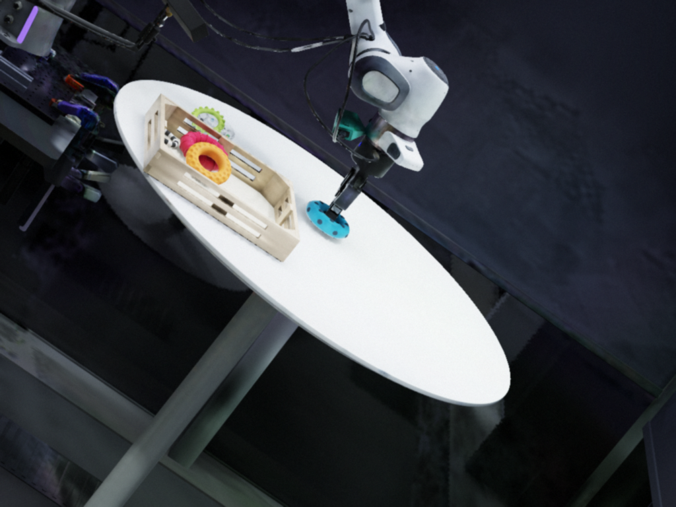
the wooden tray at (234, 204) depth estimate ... 4.11 metres.
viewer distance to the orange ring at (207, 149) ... 4.24 metres.
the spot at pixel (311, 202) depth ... 4.45 metres.
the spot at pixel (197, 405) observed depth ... 4.51 metres.
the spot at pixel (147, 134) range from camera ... 4.20 metres.
